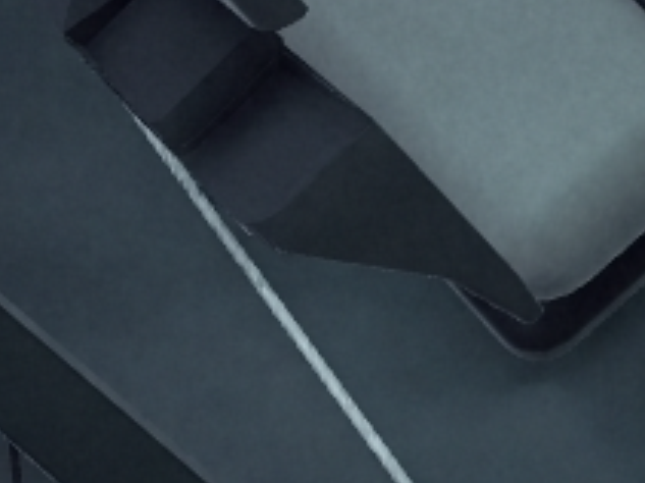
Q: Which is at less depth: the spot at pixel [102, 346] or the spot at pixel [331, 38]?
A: the spot at pixel [331, 38]
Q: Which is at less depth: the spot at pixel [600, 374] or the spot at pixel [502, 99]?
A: the spot at pixel [502, 99]
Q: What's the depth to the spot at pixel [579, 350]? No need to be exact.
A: roughly 93 cm
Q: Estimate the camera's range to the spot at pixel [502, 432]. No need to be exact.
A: roughly 93 cm
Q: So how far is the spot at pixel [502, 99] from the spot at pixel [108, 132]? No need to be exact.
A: roughly 31 cm
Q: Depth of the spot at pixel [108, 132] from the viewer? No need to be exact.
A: roughly 101 cm
